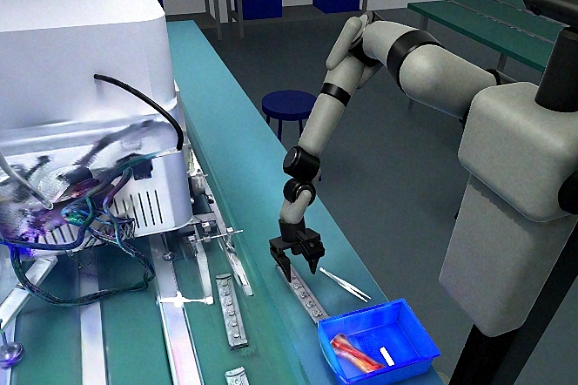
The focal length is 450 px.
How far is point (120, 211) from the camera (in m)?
1.00
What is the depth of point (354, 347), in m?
0.95
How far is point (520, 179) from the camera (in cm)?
61.3
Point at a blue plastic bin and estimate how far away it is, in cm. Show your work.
Position in the image: (375, 324)
Endpoints: (367, 308), (391, 383)
Apparent size = sqrt((391 - 367)^2 + (383 - 308)^2) = 79 px
Real size ≈ 15.7 cm
Depth = focal length * real size / apparent size = 450 * 15.7 / 79 = 89.4 cm
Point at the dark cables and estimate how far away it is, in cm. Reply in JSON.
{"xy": [94, 211], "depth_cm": 86.8}
